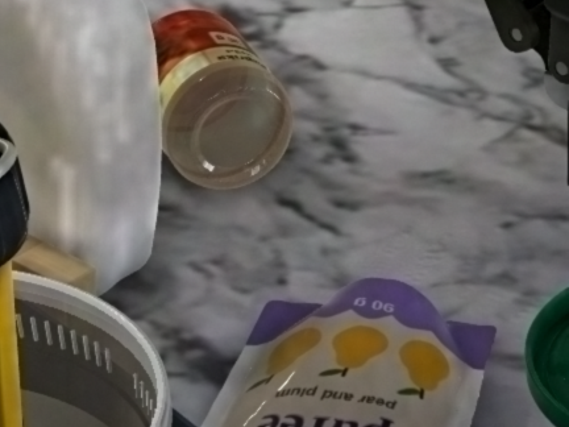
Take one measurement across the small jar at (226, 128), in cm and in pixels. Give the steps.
True span ~ 5.8 cm
Endpoints: (219, 21), (231, 188)
Apparent span = sqrt((231 - 219)**2 + (188 - 21)**2) = 167 px
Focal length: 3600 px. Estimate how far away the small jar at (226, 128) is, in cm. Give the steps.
Depth = focal length * true span / apparent span = 3600 * 5.8 / 167 = 125.0 cm
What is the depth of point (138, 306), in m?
1.136
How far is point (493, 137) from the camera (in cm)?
121.5
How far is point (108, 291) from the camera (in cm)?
114.5
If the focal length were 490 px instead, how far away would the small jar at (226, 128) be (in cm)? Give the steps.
Depth = focal length * true span / apparent span = 490 * 5.8 / 167 = 17.0 cm
